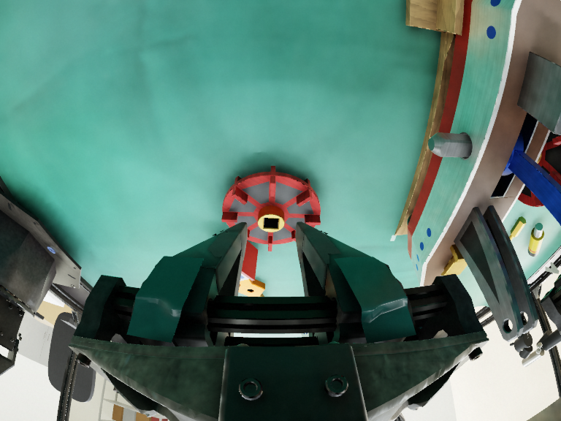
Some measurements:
Query: How far away does the spot at (165, 205) sit from the point where this was shot? (Unit: cm)
Result: 17.7cm
Query: Is distance camera to the wheel at pixel (293, 199) smaller than 8cm? Return a boolean.
Result: False
Query: Depth estimate for the yellow cylinder at pixel (535, 240), please. (Unit: cm)
Result: 20.2cm
Query: I want to know how far the wheel at pixel (293, 199) is from the yellow cylinder at pixel (535, 240). (Unit: cm)
Result: 34.8cm
Query: Report the depth value at the spot at (175, 206). (Unit: cm)
Result: 17.9cm
Query: Work out how far the spot at (115, 97) is from the camera's viewpoint. (Unit: cm)
Result: 11.3cm
